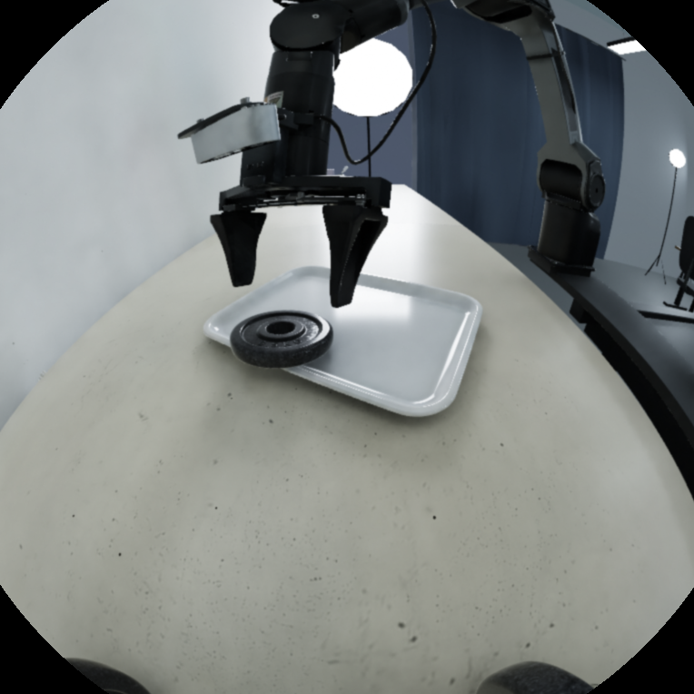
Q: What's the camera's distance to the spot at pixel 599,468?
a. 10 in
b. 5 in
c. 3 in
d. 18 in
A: b
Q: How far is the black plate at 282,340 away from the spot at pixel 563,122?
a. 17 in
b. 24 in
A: a
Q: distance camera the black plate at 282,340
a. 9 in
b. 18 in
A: a
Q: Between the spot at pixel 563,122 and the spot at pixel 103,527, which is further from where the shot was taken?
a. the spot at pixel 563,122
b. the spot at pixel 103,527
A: a
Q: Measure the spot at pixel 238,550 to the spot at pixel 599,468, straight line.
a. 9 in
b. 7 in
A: a
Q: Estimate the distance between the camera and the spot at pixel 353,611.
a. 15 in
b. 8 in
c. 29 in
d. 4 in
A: d
